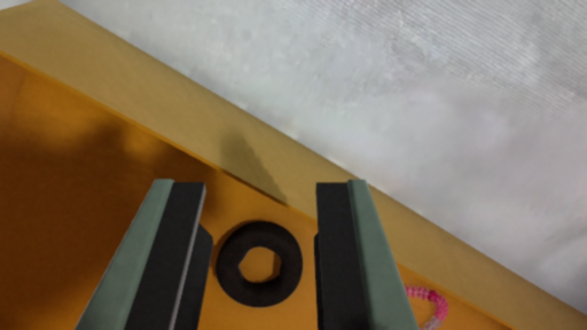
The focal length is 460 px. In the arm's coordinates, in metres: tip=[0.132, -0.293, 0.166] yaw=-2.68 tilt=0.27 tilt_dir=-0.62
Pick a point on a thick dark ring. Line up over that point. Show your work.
Thick dark ring: at (244, 236)
Where the gripper would land: (304, 110)
Gap right in the picture: about -0.026 m
Gap up in the picture: about -0.060 m
Picture right, in the arm's axes = (cos(yaw), sin(yaw)) = (cos(-2.68), sin(-2.68)) = (-0.895, -0.445)
Picture up, in the arm's axes = (-sin(yaw), cos(yaw)) = (0.445, -0.895)
Move = gap right * picture right + gap up * picture up = -0.026 * (-0.895, -0.445) + (-0.060) * (0.445, -0.895) = (-0.003, 0.065) m
Target = tip + move = (0.132, -0.293) + (-0.003, 0.065) = (0.129, -0.228) m
Length of the move = sqrt((-0.003)^2 + 0.065^2) = 0.065 m
Lined up before the move (within 0.02 m)? 0.065 >= 0.02, so no
